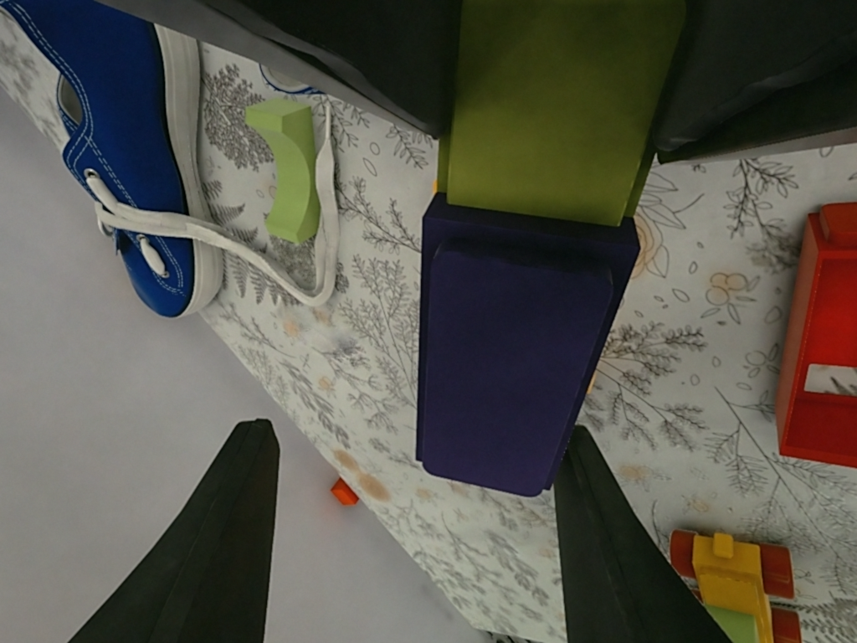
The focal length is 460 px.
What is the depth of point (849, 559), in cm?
25.2
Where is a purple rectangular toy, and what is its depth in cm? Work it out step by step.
Location: (515, 383)
Edge pixels: (418, 336), (599, 359)
Size in the image = sqrt((599 - 418)**2 + (359 - 336)**2) = 182 px
Physical size ~ 3.2 cm
Distance from the camera = focal length * physical size / size in the image = 460 * 3.2 / 182 = 8.1 cm
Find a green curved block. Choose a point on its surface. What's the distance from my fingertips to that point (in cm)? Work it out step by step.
Where the fingertips would meet: at (416, 457), depth ~ 12.1 cm
Green curved block: at (287, 217), depth ~ 28.2 cm
Ahead = object depth - fingertip depth = 28.2 - 12.1 = 16.1 cm
Right of the fingertips ~ -8.3 cm
Down from the fingertips ~ -9.9 cm
Straight-line distance = sqrt(ahead**2 + right**2 + down**2) = sqrt(16.1**2 + (-8.3)**2 + (-9.9)**2) = 20.6 cm
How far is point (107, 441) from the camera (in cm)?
38.7
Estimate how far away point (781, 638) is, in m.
0.278
